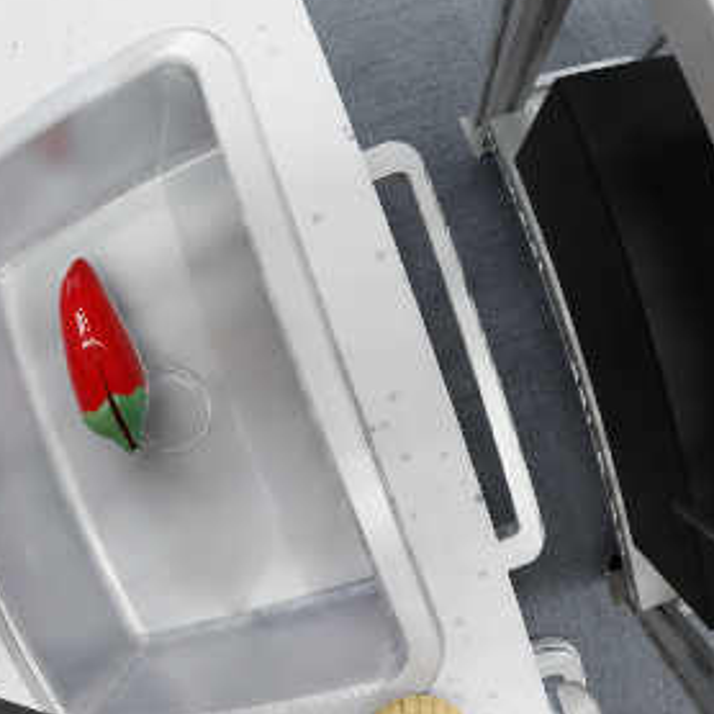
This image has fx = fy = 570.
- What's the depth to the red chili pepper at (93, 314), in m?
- 0.220 m
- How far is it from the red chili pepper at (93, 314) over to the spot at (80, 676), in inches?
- 6.3 in
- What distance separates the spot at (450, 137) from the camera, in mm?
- 715 mm
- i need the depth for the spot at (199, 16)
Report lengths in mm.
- 169 mm
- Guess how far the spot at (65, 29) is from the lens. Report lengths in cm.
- 17.6 cm
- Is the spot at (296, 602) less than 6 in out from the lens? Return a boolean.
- False
